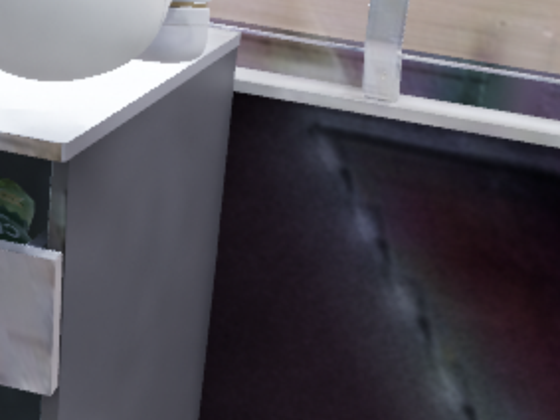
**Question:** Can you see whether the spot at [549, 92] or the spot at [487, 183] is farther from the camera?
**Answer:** the spot at [549, 92]

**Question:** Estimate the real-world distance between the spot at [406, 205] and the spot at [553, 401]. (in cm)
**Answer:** 41 cm

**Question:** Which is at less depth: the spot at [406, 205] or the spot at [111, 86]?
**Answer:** the spot at [111, 86]

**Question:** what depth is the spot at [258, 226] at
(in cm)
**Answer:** 166 cm

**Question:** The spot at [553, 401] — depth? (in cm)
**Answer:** 165 cm

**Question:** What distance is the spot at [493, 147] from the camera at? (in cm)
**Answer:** 153 cm

